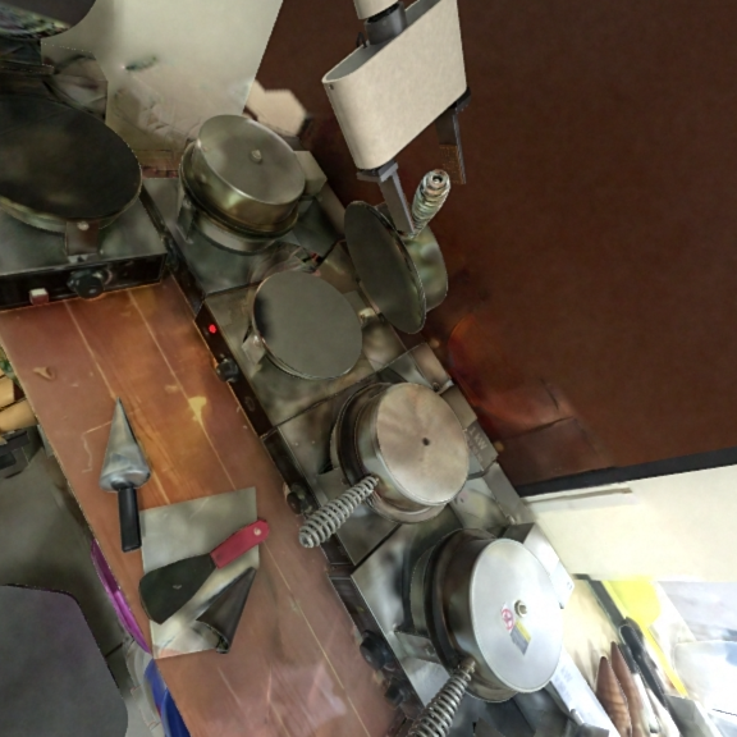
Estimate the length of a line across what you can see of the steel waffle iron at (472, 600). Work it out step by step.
Actual size ≈ 33.6 cm
Edge pixels: (369, 665), (554, 551)
Apparent size = √((554 - 369)² + (665 - 551)²) = 217 px
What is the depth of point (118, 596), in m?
0.73
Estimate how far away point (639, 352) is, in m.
0.54
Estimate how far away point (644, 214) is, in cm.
49.0
